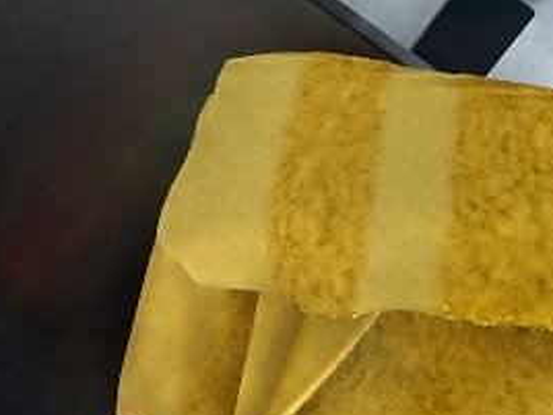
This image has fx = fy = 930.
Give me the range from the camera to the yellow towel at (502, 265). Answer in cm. Roughly 15 cm.
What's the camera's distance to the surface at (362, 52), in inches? Roughly 8 in.
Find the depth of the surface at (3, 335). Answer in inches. Roughly 9 in.
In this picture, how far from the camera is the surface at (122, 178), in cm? Roughly 21 cm.
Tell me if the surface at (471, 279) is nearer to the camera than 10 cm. No.
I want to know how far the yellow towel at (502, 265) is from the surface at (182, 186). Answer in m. Roughly 0.06 m.
